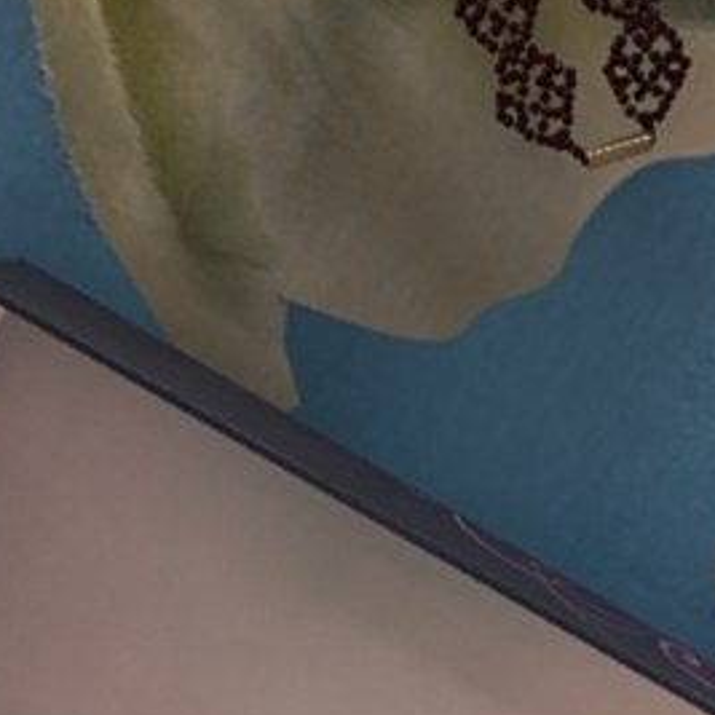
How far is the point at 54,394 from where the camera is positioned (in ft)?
0.69

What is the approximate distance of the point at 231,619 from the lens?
0.21m

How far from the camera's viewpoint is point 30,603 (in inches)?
8.46

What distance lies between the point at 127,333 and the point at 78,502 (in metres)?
0.04

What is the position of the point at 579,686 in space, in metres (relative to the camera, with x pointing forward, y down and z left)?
(0.204, 0.072, -0.048)

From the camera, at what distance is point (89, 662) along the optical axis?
0.706 feet

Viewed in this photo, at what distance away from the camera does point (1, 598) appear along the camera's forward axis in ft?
0.71

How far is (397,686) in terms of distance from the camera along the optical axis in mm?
208

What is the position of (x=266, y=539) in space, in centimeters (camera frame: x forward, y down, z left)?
(20.8, 3.9, 1.9)

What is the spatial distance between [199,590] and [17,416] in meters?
0.05

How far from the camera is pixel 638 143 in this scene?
7.41 inches

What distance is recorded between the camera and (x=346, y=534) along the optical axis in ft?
0.68

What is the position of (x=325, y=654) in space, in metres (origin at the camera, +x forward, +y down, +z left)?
(0.209, 0.065, 0.007)

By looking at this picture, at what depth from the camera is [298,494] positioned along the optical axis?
20.6 cm

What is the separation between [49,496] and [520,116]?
12.1 cm
